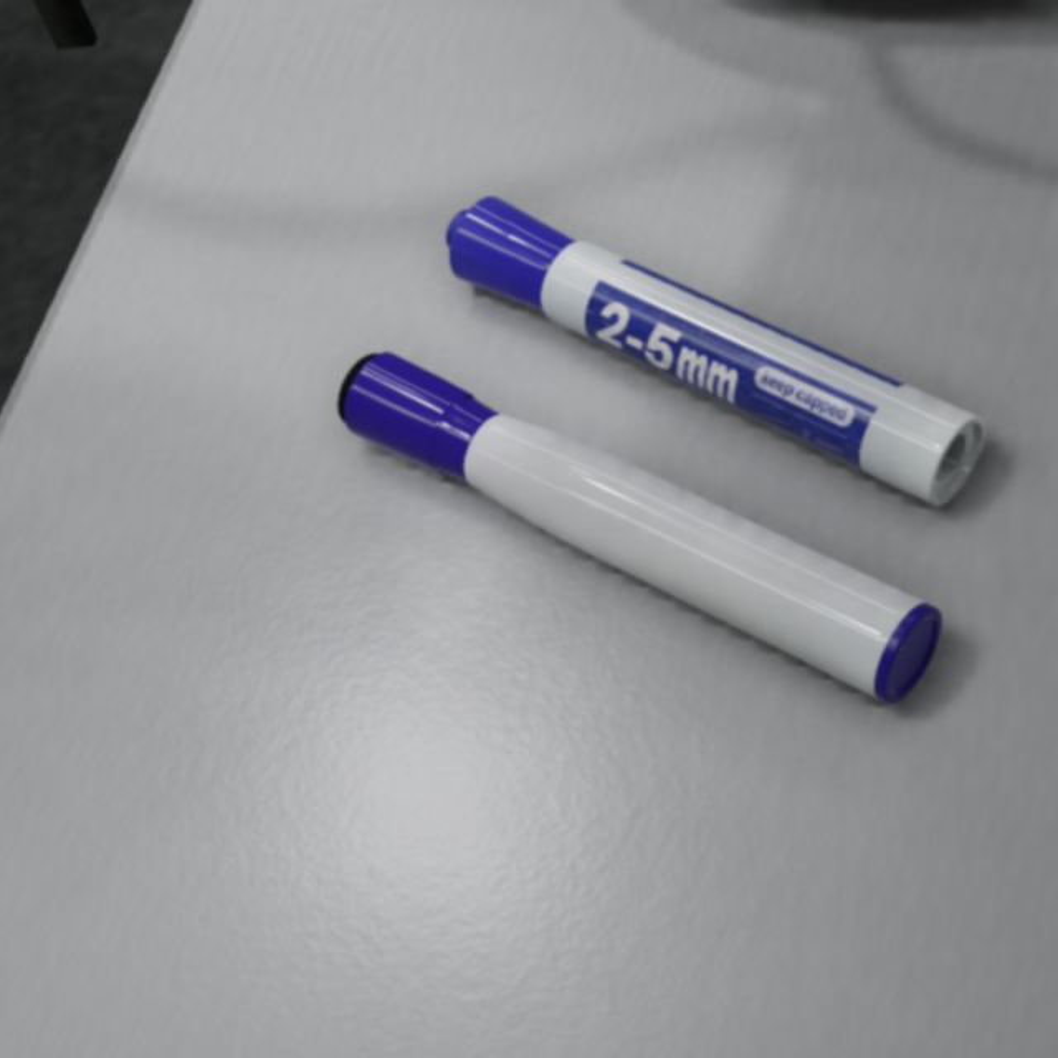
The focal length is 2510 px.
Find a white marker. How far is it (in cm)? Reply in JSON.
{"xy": [594, 491], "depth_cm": 47.0}
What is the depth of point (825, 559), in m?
0.450
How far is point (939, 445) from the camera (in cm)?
45.4
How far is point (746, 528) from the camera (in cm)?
45.7
